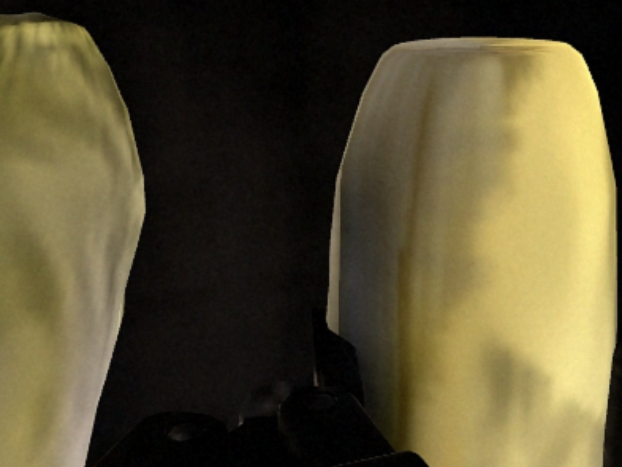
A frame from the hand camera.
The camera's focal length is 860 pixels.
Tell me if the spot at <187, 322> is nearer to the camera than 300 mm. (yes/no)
yes
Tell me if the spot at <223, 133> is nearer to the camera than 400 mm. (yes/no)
yes
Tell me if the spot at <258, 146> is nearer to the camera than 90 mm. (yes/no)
no
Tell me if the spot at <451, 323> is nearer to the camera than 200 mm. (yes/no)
yes
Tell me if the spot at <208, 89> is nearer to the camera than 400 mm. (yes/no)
yes
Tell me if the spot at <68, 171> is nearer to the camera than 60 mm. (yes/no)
no
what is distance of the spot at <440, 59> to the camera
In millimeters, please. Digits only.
126
